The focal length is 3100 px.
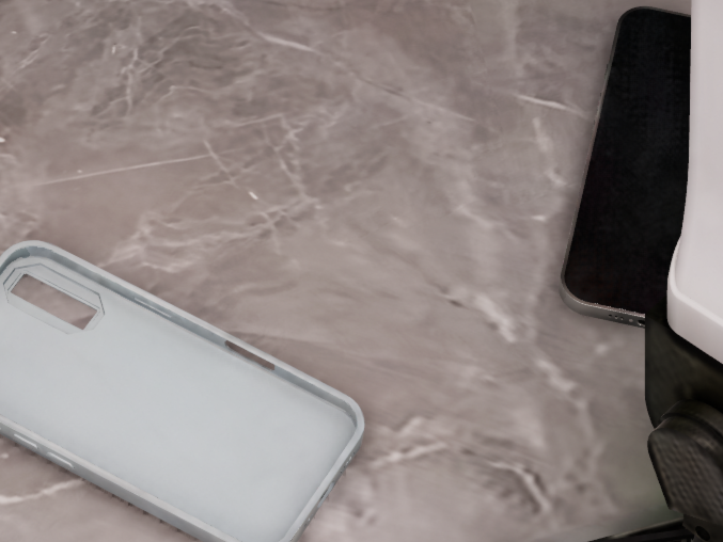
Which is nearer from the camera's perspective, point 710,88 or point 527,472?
point 710,88

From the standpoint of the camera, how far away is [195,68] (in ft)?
3.961

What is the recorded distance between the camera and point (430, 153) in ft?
3.909

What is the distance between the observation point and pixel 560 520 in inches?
43.27

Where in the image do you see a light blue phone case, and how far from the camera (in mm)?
[49, 380], 1114 mm

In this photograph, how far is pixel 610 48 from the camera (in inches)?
48.35

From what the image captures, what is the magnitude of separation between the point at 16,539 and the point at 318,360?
0.433 ft

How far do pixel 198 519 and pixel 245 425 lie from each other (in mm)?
49

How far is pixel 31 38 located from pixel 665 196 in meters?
0.254

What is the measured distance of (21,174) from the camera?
3.845ft

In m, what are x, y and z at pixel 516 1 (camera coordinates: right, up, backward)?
(0.062, 0.108, -1.239)

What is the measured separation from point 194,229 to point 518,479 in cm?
15.9

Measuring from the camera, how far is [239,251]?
115.8 cm

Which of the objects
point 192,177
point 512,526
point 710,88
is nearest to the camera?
point 710,88

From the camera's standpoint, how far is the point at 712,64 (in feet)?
2.886

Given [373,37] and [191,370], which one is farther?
[373,37]

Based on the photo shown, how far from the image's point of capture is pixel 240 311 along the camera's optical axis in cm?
114.2

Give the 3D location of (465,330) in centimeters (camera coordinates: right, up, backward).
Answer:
(3.8, -2.2, -114.4)
